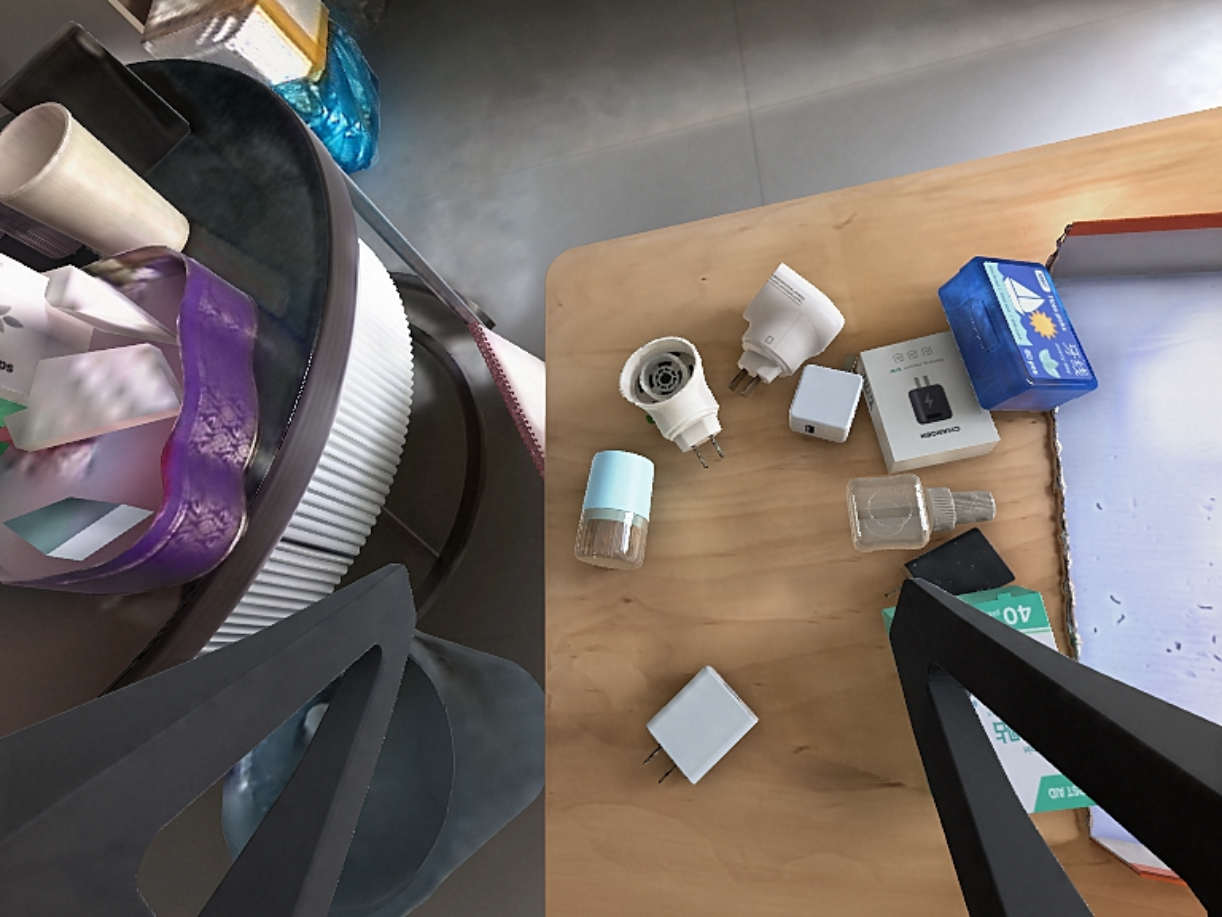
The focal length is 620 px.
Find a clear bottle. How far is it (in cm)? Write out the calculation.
Position in the image: (909, 515)
Edge pixels: (900, 474), (905, 548)
Size in the image = sqrt((905 - 900)^2 + (548 - 474)^2) = 74 px
True size: about 4.1 cm
Distance from the camera = focal length * true size / size in the image = 620 * 4.1 / 74 = 34.4 cm
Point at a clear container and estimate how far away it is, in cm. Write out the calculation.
Position in the image: (624, 478)
Edge pixels: (589, 477), (652, 489)
Size in the image = sqrt((652 - 589)^2 + (489 - 477)^2) = 64 px
True size: about 4.0 cm
Distance from the camera = focal length * true size / size in the image = 620 * 4.0 / 64 = 38.8 cm
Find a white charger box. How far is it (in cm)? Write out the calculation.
Position in the image: (920, 376)
Edge pixels: (908, 341), (945, 461)
Size in the image = sqrt((945 - 908)^2 + (461 - 341)^2) = 126 px
True size: about 7.5 cm
Distance from the camera = focal length * true size / size in the image = 620 * 7.5 / 126 = 36.9 cm
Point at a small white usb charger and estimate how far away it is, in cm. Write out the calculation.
Position in the image: (828, 417)
Edge pixels: (798, 384), (857, 402)
Size in the image = sqrt((857 - 798)^2 + (402 - 384)^2) = 62 px
True size: about 3.6 cm
Distance from the camera = focal length * true size / size in the image = 620 * 3.6 / 62 = 36.0 cm
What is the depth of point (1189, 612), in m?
0.313
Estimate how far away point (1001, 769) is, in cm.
9.1
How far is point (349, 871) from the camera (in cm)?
57.5
